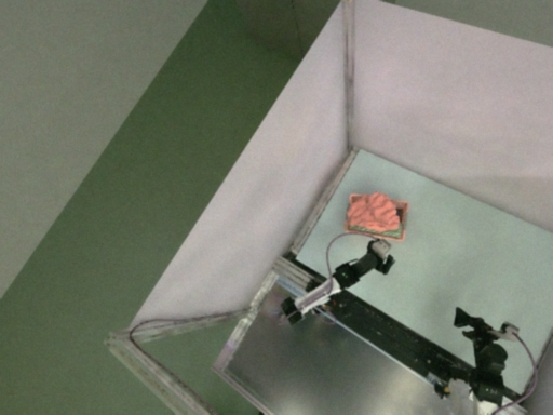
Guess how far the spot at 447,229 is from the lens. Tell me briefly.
Around 1.53m.
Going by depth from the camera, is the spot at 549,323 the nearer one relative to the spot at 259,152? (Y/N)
N
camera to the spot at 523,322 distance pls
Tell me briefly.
Around 1.37m.
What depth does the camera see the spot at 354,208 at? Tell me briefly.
Roughly 1.53m.
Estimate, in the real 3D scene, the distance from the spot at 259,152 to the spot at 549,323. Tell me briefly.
Somewhere around 1.45m.
